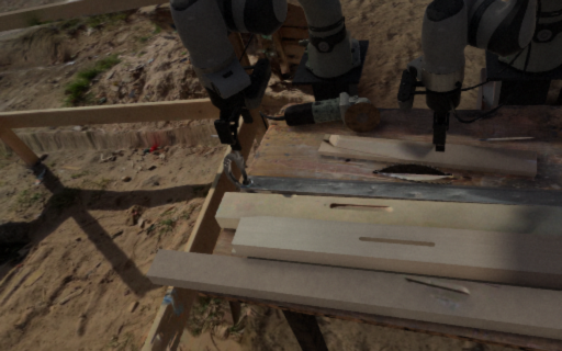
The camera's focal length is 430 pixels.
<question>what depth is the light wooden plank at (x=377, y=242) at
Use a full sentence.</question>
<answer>The range from the camera to the light wooden plank at (x=377, y=242) is 34.9 inches.</answer>
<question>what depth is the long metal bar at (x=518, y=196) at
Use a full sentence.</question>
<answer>The range from the camera to the long metal bar at (x=518, y=196) is 38.3 inches.</answer>
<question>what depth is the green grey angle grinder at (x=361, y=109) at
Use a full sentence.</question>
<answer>The range from the camera to the green grey angle grinder at (x=361, y=109) is 46.7 inches.</answer>
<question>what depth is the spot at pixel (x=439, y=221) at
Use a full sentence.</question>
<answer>The range from the camera to the spot at pixel (x=439, y=221) is 36.6 inches.</answer>
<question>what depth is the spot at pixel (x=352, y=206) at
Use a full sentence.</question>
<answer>The range from the camera to the spot at pixel (x=352, y=206) is 39.7 inches.</answer>
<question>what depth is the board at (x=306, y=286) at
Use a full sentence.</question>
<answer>The range from the camera to the board at (x=306, y=286) is 35.6 inches.</answer>
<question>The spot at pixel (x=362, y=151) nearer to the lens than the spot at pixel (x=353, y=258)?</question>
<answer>no</answer>
